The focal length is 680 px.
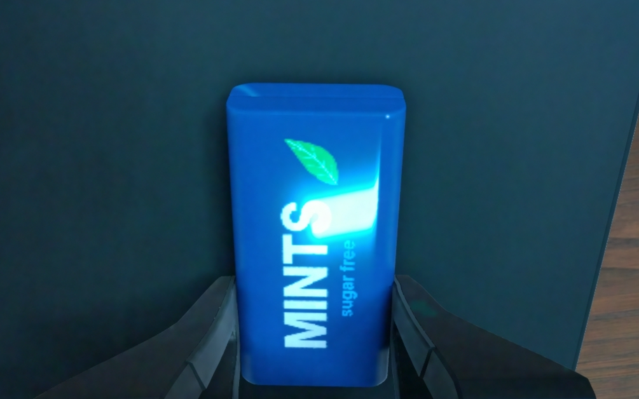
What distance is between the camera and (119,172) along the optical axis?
0.177 metres

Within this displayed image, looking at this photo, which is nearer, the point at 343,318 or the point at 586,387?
the point at 586,387

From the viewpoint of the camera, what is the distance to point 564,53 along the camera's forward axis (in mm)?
164

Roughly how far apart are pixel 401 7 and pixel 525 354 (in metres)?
0.086

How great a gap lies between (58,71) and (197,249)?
0.059 metres

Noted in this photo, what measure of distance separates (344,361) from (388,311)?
1.8 centimetres

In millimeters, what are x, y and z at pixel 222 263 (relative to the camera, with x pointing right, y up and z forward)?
(-27, -18, 190)

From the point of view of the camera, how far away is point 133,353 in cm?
12.4

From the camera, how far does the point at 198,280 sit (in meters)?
0.193

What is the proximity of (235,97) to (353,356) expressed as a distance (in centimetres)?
7.2

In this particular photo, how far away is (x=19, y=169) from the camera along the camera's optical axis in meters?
0.177

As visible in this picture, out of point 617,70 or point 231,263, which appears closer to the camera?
point 617,70

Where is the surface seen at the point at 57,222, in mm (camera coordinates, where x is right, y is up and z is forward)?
(-71, -6, 184)

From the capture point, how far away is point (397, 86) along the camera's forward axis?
0.168 meters

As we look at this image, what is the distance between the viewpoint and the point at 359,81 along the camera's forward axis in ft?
0.548

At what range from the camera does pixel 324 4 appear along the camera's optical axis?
0.159m

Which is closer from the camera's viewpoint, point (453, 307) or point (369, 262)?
point (369, 262)
